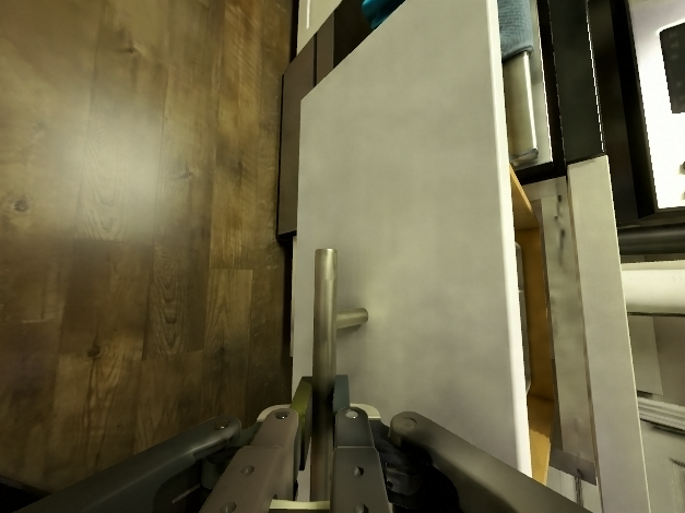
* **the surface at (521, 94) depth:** 34.4 centimeters
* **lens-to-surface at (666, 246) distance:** 58.8 centimeters
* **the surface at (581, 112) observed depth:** 33.0 centimeters
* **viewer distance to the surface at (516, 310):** 9.5 centimeters
